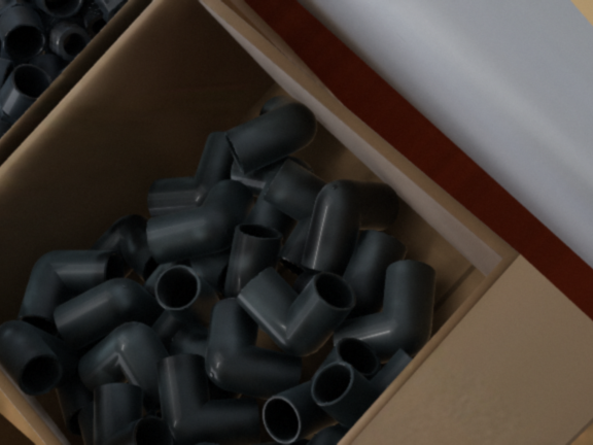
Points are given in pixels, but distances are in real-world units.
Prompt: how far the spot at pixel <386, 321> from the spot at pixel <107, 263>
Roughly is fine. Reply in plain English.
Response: approx 0.2 m

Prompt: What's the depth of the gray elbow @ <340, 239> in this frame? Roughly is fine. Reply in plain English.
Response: Around 1.6 m.

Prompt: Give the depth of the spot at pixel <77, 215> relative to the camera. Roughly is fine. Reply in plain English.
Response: Maybe 1.7 m.

